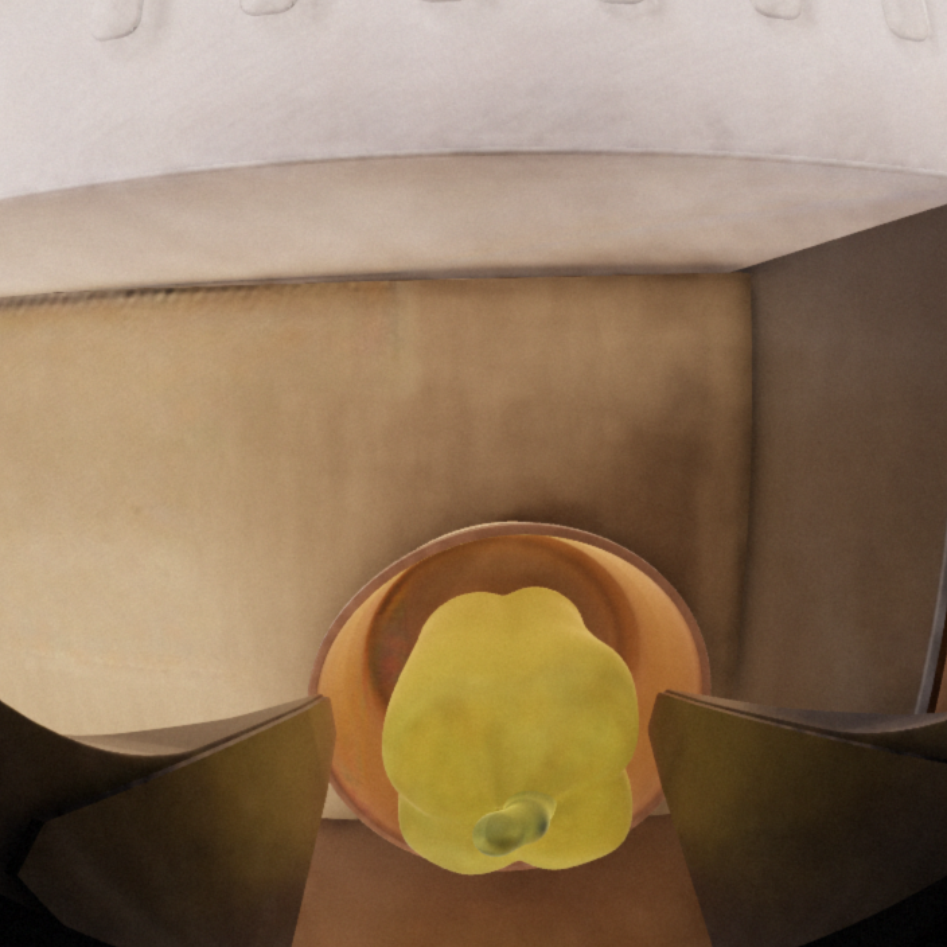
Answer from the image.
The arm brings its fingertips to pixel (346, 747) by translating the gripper 3.1 centimeters left, 2.5 centimeters down and 1.1 centimeters forward.
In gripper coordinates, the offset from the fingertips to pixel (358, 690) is 3.0 centimeters left, 2.3 centimeters down and 2.7 centimeters forward.
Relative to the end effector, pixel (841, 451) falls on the right.
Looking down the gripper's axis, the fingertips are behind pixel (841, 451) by 1.5 centimeters.
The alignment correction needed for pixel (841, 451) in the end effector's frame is 6.3 centimeters right and 4.6 centimeters up.
